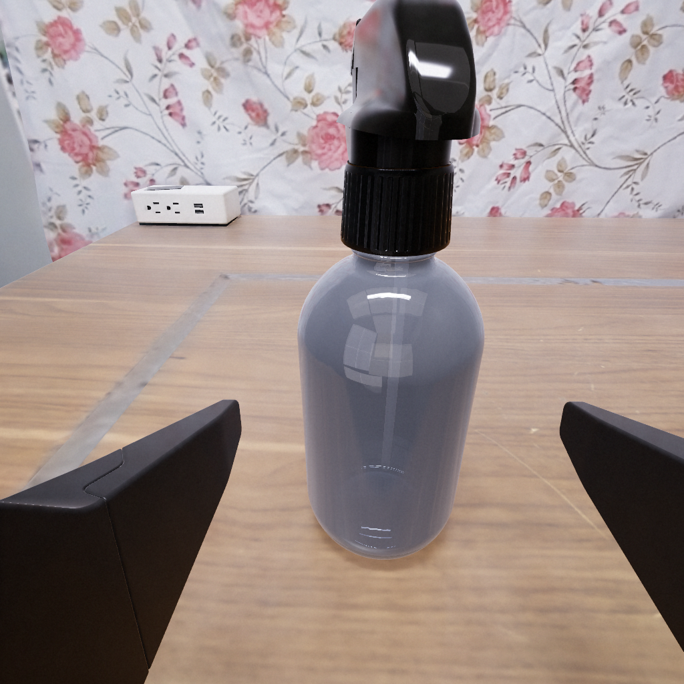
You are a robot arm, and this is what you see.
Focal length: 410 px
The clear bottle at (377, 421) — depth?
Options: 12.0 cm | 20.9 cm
12.0 cm

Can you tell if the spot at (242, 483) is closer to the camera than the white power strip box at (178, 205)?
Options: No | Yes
Yes

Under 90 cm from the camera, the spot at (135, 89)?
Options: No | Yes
Yes

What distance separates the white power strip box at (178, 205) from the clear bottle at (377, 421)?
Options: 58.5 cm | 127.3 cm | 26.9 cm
58.5 cm

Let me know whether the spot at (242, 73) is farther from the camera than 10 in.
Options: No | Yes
Yes

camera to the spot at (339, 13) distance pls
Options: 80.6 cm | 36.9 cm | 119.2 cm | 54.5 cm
54.5 cm

